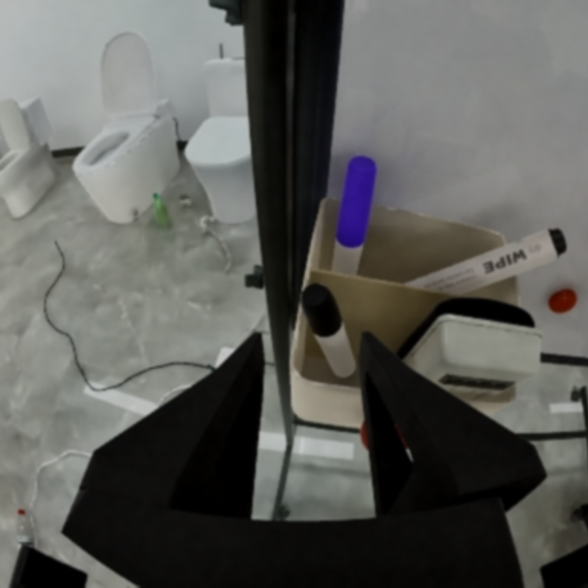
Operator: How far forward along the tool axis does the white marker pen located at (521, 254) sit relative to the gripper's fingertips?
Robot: The remaining forward travel before the fingers are even with the white marker pen located at (521, 254) is 4.0 cm.
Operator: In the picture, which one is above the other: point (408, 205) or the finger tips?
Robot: Point (408, 205) appears above the finger tips in the picture.
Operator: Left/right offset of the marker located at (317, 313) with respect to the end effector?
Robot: To be in line with the marker located at (317, 313), the fingertips should slide 0.3 cm to the right.
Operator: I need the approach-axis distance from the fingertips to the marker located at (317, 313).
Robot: Moving straight along its axis, the tool tip reaches the level of the marker located at (317, 313) after 2.6 cm.
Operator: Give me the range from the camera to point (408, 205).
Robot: The depth of point (408, 205) is 17.8 cm.
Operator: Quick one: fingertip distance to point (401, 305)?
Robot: The gap between the jaw tips and point (401, 305) is about 7.0 cm.
